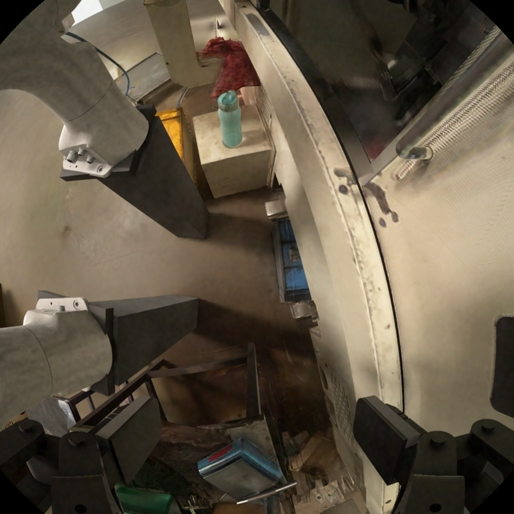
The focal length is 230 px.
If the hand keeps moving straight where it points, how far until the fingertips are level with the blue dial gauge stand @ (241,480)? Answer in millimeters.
236mm
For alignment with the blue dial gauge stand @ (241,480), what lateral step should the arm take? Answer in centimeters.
2.9cm to the left
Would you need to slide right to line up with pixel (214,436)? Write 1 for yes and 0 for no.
0
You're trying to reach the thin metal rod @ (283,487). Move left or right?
right
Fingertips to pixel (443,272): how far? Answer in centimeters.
17.3cm
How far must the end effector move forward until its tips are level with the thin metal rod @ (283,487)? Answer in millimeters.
230mm
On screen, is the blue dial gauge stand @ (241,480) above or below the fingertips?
below
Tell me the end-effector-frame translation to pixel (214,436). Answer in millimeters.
77mm to the left, 218mm down, 267mm forward
